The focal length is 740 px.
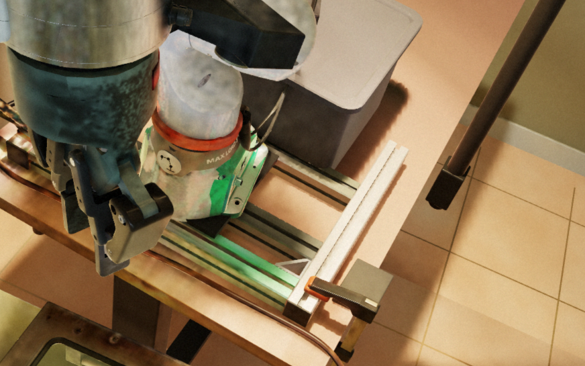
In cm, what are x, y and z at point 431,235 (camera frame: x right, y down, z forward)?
(43.3, 16.3, 228.2)

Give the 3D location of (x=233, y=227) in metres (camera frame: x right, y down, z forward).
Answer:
(-0.090, 0.067, 1.121)

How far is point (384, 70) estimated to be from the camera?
1.143 metres

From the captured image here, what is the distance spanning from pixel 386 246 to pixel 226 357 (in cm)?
81.8

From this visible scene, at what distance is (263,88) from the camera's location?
1144 millimetres

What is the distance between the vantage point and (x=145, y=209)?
395 mm

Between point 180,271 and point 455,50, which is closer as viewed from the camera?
point 180,271

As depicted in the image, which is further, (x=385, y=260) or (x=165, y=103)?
(x=385, y=260)

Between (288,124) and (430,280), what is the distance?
44.90 inches

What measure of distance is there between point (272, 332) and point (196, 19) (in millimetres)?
717

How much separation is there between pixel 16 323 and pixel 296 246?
16.77 inches

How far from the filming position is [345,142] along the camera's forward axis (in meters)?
1.224

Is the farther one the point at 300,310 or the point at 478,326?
the point at 478,326

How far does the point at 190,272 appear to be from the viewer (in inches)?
41.93

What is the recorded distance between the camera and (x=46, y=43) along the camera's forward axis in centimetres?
32.9

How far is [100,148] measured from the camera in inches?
15.37

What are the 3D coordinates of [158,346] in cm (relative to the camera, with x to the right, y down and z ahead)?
(-22.6, 27.6, 124.4)

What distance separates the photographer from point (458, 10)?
1.655m

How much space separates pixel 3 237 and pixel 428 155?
1192mm

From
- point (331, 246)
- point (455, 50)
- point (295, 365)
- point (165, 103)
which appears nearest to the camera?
point (165, 103)

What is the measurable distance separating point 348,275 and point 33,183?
0.494 metres

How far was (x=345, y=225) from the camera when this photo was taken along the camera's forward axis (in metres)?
1.135

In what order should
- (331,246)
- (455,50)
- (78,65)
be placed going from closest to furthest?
(78,65), (331,246), (455,50)
